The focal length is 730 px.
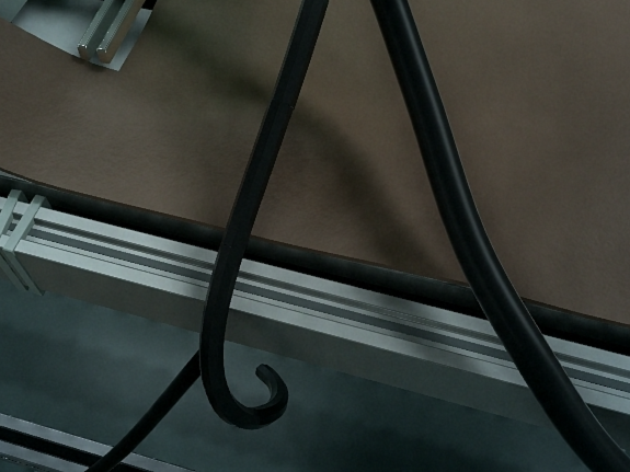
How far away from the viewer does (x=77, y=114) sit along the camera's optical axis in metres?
0.218

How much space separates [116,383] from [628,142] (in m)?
0.846

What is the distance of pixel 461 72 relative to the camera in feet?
0.741

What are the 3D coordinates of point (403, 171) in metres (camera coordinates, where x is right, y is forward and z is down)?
(0.025, 0.207, -0.018)

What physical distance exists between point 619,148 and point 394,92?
0.216ft

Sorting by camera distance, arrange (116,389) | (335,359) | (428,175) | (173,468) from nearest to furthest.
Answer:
(428,175)
(335,359)
(173,468)
(116,389)

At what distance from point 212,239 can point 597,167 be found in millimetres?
110

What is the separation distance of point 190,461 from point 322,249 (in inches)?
30.24

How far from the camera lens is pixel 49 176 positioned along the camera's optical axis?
20.9 cm

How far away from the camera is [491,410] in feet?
0.670

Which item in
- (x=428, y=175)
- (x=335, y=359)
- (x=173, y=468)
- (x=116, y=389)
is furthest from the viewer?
(x=116, y=389)

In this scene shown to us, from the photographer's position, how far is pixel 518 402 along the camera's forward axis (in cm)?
19.4

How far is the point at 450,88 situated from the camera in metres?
0.223

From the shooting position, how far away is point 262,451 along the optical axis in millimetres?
905

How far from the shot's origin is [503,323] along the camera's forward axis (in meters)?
0.172

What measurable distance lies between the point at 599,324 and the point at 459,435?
0.767 m

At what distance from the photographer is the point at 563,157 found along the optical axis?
0.209m

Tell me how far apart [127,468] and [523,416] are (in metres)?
0.615

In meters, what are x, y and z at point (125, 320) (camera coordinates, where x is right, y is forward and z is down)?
(-0.259, 0.996, 0.115)

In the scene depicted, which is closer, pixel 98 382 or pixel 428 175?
pixel 428 175

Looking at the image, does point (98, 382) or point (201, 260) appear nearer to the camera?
point (201, 260)

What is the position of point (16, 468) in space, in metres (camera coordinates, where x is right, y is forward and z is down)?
(-0.366, 0.893, 0.285)
